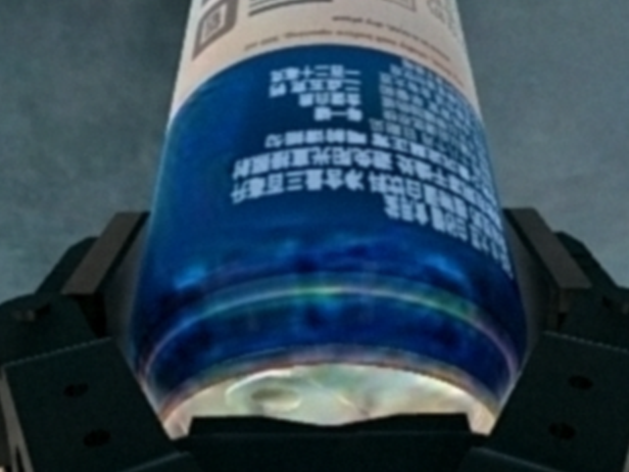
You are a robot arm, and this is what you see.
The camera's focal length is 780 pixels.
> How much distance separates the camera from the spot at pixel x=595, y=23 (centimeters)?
22.3
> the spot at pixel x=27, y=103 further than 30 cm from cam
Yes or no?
no
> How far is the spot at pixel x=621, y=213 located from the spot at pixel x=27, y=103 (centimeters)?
21.4
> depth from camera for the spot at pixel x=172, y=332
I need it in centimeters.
11.8
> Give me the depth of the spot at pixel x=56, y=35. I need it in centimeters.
22.8
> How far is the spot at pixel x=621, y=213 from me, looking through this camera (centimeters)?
29.3
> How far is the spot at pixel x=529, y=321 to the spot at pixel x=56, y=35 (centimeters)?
16.5
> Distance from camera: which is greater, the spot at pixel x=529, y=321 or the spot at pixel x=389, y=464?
spot at pixel x=529, y=321
